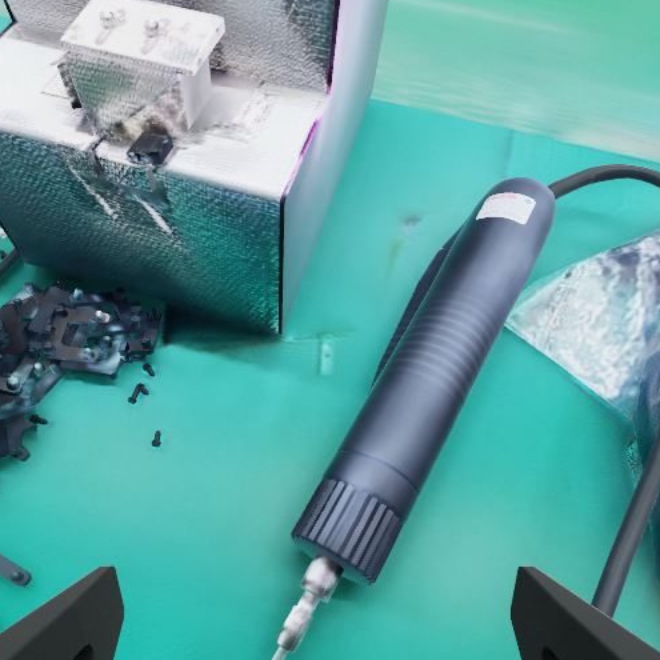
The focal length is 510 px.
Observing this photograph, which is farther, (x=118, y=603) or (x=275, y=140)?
(x=275, y=140)

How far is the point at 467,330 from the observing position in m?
0.199

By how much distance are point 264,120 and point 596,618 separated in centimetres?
16.7

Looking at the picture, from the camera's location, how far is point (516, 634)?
0.100 m

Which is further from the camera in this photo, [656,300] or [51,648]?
[656,300]

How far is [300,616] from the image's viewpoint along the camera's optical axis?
0.151 meters

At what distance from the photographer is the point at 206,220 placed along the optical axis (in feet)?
0.582

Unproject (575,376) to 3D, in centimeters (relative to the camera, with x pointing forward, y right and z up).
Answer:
(23.1, 10.7, -2.2)

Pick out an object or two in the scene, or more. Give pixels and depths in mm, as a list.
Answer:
- black screwdriver cable (639, 504): 154 mm
- dark electric screwdriver (480, 291): 208 mm

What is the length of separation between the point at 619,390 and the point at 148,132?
0.691 feet

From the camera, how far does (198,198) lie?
0.556ft

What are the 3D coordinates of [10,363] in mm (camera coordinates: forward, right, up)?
(196, -127, -14)

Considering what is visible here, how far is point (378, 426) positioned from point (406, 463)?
0.63 inches

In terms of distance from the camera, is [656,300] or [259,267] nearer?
[259,267]

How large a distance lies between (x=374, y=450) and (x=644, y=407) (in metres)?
0.125

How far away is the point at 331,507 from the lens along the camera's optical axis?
0.529 ft

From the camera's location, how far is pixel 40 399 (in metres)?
0.200

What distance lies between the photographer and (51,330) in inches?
8.09
